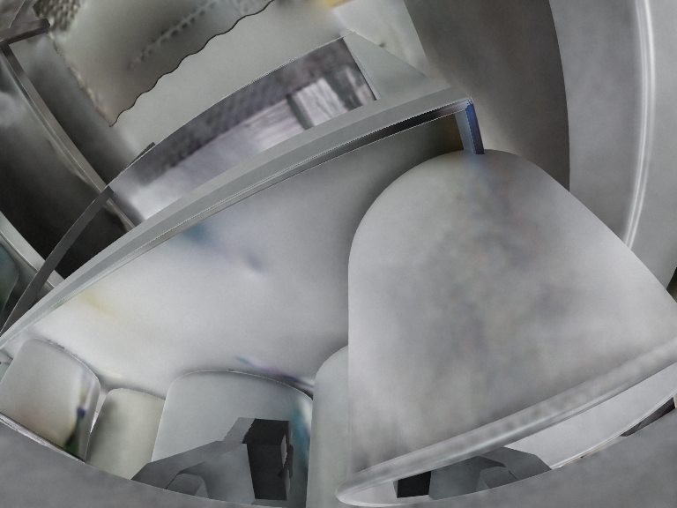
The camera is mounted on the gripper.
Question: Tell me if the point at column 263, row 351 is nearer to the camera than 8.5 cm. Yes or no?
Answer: no

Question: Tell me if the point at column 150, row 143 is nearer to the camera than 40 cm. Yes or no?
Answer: no

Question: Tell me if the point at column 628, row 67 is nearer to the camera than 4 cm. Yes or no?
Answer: no

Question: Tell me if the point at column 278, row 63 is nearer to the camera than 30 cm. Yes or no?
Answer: no

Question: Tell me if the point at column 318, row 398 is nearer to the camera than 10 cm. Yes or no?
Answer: no

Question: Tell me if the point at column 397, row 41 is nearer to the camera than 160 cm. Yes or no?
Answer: yes

